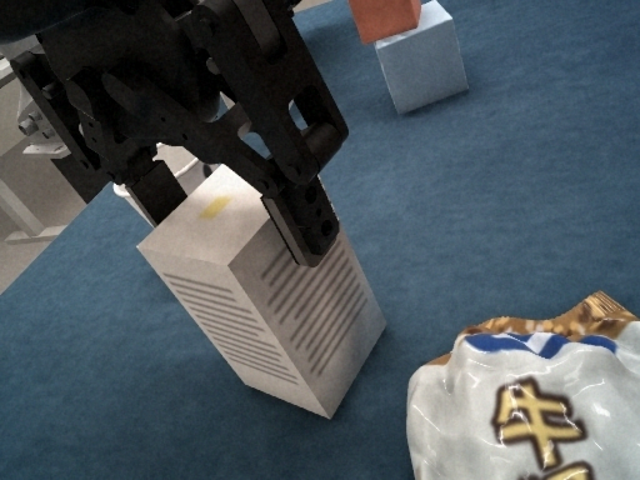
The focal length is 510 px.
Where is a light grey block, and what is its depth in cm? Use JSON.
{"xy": [434, 46], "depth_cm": 43.3}
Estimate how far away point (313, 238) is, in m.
0.193
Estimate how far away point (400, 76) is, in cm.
44.8
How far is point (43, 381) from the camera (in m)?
0.370
